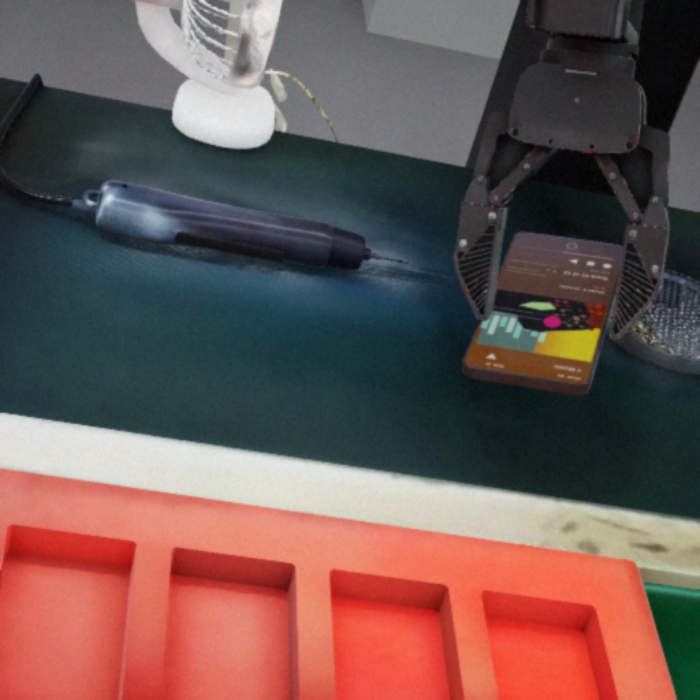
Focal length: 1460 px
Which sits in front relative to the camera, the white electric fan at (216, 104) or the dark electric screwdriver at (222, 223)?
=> Pretty sure it's the dark electric screwdriver.
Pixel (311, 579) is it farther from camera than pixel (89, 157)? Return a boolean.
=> False
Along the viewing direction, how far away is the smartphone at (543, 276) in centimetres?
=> Maybe 94.3 centimetres.
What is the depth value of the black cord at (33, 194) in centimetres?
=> It's roughly 98.8 centimetres from the lens.
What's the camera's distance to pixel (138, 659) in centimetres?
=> Its depth is about 68.4 centimetres.
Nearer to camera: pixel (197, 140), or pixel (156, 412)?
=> The closer one is pixel (156, 412).
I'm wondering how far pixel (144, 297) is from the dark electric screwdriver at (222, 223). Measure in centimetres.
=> Looks like 8.0 centimetres.
